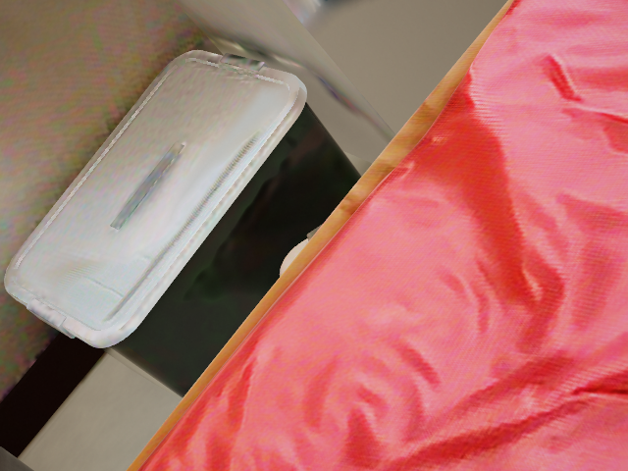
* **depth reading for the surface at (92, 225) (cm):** 210
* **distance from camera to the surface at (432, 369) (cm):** 121
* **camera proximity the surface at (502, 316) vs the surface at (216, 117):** surface at (502, 316)
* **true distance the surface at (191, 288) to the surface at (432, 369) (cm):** 81
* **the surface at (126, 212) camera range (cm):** 207
